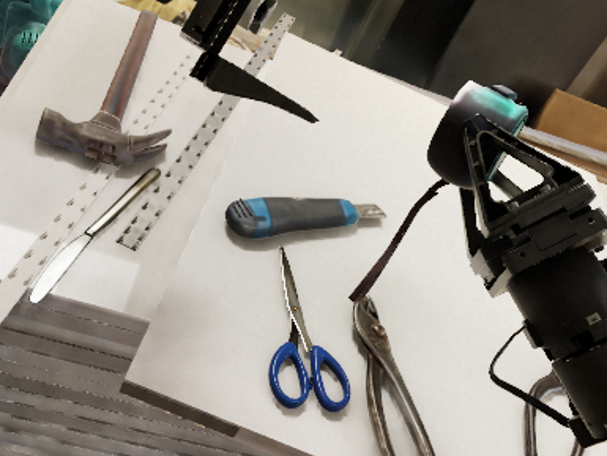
**Question:** Determine whether point 445,295 is located at a distance greater than 20 inches from the camera.
**Answer:** Yes.

**Question:** In this image, which is closer: point 401,186 or the white perforated strip at 103,172?
**Answer:** white perforated strip at 103,172

**Question:** Give an estimate of the distance between the blue scissors at 290,352 and the grey perforated metal strip at 208,127. Use inches. Digits only.
**Answer:** 12.6

**Question:** Next: point 18,111 or the grey perforated metal strip at 208,127, which is closer to the camera?
**Answer:** point 18,111

**Question:** What's the camera depth reading for the metal table knife at 62,267 (inches)? Digits only.
**Answer:** 21.6

**Question:** Which one is closer to the lens, point 148,335 or point 590,310, in this image?
**Answer:** point 590,310

**Question:** How distant is point 445,295 from the dark metal pliers at 368,335 (inches)? Digits only.
**Answer:** 5.3

